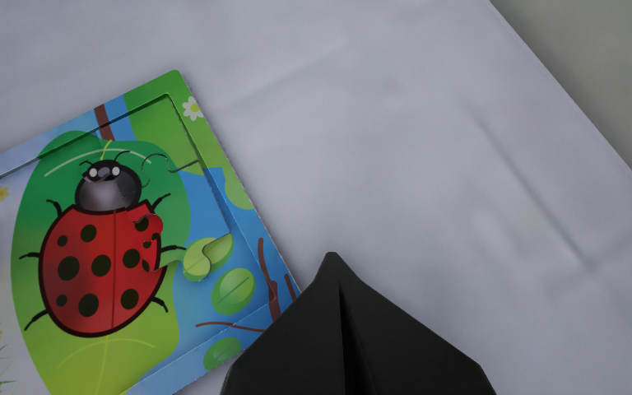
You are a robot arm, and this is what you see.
Q: lateral offset of the point at (262, 76) from the end effector's fingertips.
37 mm to the left, approximately.
How far does the hand have to reach forward to get level with the point at (571, 156)?
44 mm.
Is the point at (11, 181) within a radius of 100 mm around the gripper fingertips? Answer yes or no.
No
Is the point at (571, 156) left or right of the gripper, and by how much?
Best guess: 130 mm to the right.
Along the gripper's pointing direction, would the point at (262, 76) lie beyond a 100 mm advance? Answer yes or no.
No
